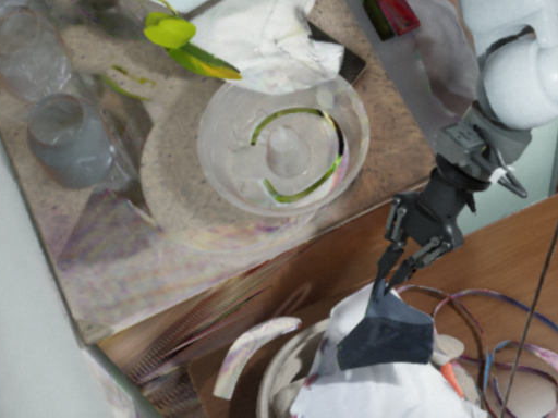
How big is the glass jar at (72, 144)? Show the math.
Actual span ≈ 13.9 cm
Edge pixels: (43, 96), (96, 183)
Span in pixels = √((96 - 43)² + (183 - 96)²) = 102 px
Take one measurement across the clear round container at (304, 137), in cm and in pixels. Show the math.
Actual span ≈ 22.0 cm
Edge pixels: (197, 137), (369, 137)
Span in pixels = 369 - 197 = 172 px
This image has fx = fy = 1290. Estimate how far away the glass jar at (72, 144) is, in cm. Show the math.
Distance = focal length × actual span / span in pixels = 1290 × 13.9 / 102 = 175.8 cm
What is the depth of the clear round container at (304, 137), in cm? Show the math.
Distance = focal length × actual span / span in pixels = 1290 × 22.0 / 172 = 165.0 cm
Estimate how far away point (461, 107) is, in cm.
185.2
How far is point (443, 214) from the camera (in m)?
1.43
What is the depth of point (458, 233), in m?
1.45
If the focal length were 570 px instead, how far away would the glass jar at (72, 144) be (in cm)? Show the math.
Distance = focal length × actual span / span in pixels = 570 × 13.9 / 102 = 77.7 cm
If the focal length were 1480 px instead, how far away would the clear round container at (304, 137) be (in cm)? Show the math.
Distance = focal length × actual span / span in pixels = 1480 × 22.0 / 172 = 189.3 cm
